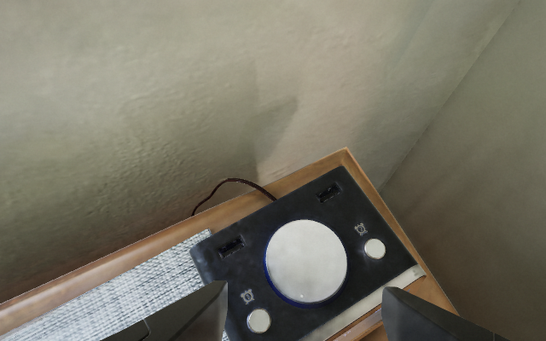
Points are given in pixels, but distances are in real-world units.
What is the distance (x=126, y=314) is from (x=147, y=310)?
1.3cm

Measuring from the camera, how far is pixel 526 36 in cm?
34.6

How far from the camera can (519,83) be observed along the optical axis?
374 millimetres

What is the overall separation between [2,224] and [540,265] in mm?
625

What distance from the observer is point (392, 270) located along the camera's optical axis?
156mm

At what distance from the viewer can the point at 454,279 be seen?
25.83 inches

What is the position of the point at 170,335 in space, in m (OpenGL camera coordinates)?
(-0.020, -0.032, -0.063)

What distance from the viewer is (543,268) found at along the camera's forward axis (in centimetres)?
44.4

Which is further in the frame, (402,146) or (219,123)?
(402,146)

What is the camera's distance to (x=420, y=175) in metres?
0.622

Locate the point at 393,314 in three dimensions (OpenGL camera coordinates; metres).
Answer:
(0.034, -0.040, -0.091)

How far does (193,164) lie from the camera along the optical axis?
1.064ft

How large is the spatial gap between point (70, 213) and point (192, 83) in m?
0.178

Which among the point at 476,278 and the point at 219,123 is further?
the point at 476,278

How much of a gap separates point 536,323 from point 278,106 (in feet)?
1.741

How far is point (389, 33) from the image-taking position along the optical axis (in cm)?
28.7

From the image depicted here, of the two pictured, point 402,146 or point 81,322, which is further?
point 402,146
